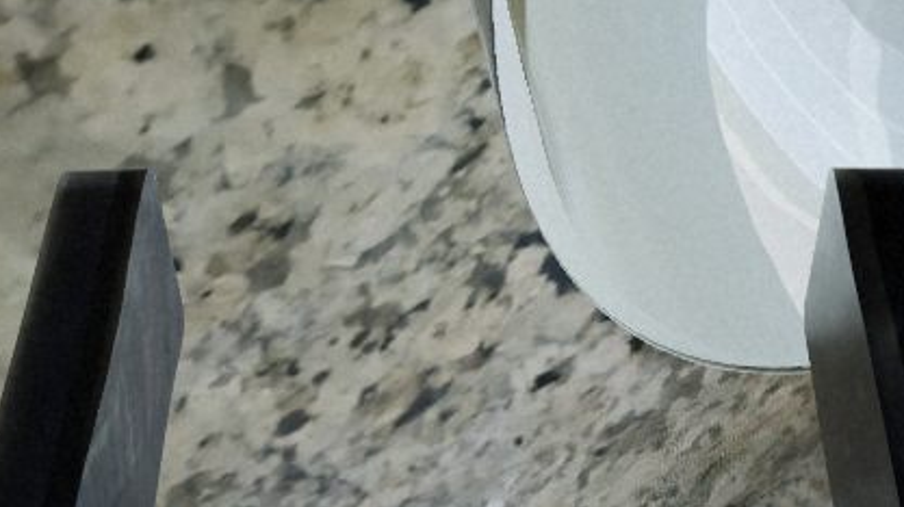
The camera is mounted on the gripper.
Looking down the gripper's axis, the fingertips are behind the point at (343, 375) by 0.131 meters.
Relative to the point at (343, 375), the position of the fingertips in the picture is higher.
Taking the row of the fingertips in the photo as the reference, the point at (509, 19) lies above it.
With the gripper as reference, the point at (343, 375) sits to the left.
